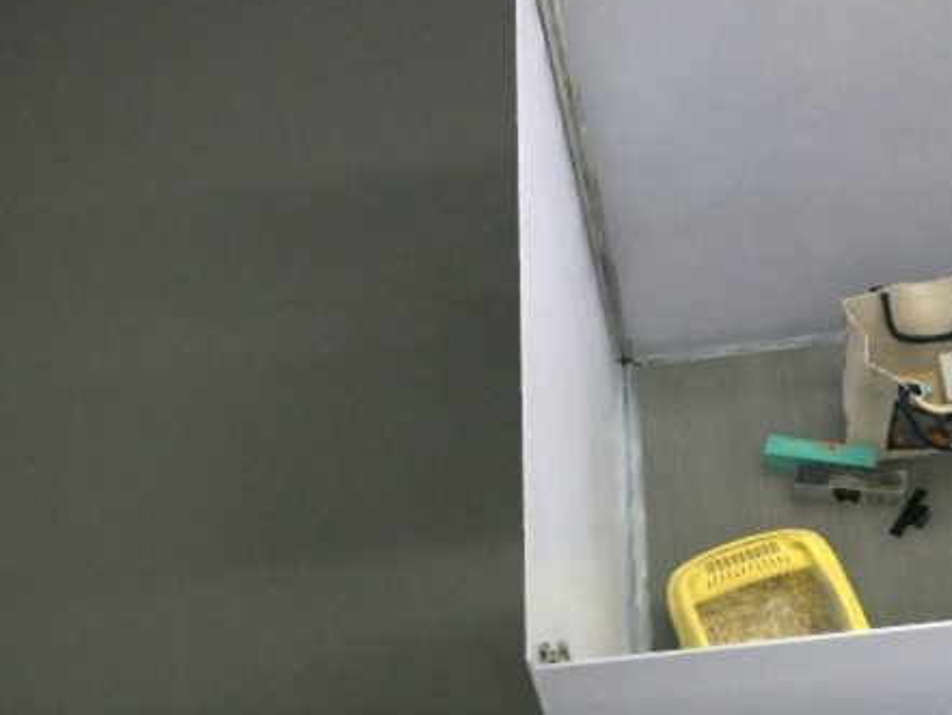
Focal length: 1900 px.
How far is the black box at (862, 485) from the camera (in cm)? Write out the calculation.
Real size ≈ 18.7 cm
Opposite edges: (794, 481), (906, 489)
Size in the image = √((906 - 794)² + (489 - 481)²) = 112 px
Depth = focal length × real size / size in the image = 1900 × 18.7 / 112 = 317.2 cm
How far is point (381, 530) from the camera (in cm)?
425.4
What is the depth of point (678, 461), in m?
3.317
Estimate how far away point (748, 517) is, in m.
3.221
